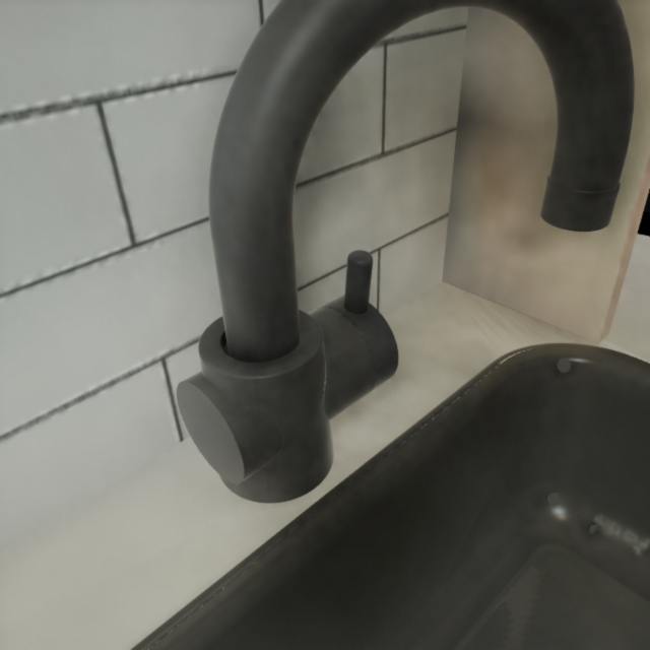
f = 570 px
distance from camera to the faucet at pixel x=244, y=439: 6 inches
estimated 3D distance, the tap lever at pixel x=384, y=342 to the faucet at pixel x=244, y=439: 2 inches
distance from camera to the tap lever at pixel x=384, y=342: 7 inches
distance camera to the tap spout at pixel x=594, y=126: 6 inches
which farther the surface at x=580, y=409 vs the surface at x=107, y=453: the surface at x=580, y=409
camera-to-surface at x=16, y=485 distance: 6 inches
